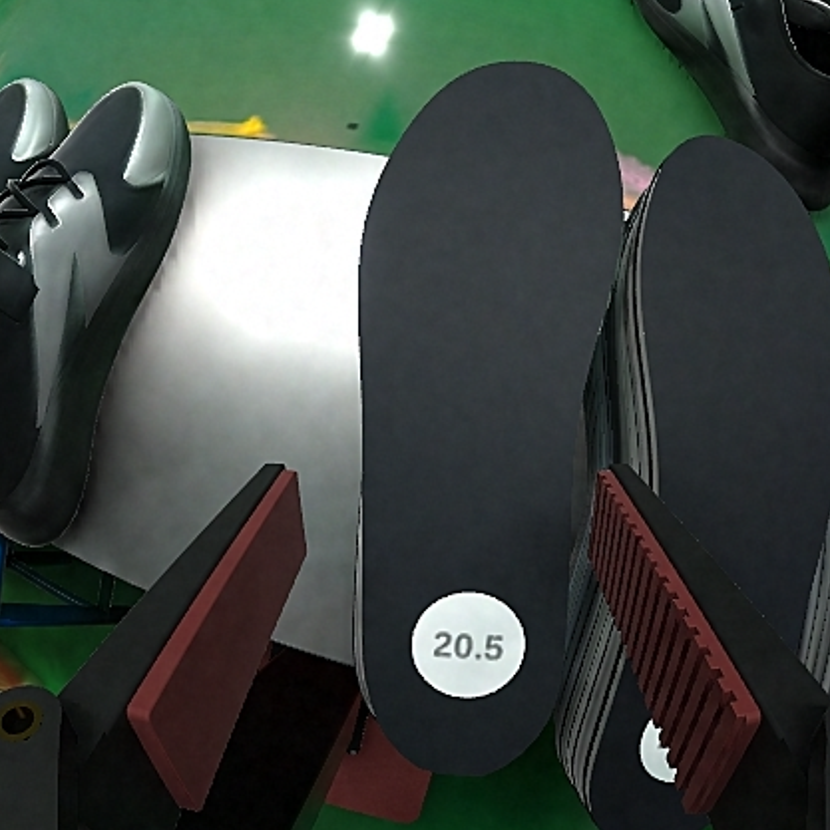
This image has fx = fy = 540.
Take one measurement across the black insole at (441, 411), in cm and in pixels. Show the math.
Real size ≈ 5.7 cm
Endpoints: (362, 400), (576, 430)
Size in pixels = sqrt((576 - 362)^2 + (430 - 400)^2) = 216 px
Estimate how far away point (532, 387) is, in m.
0.142
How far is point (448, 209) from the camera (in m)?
0.152
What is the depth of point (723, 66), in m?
0.261
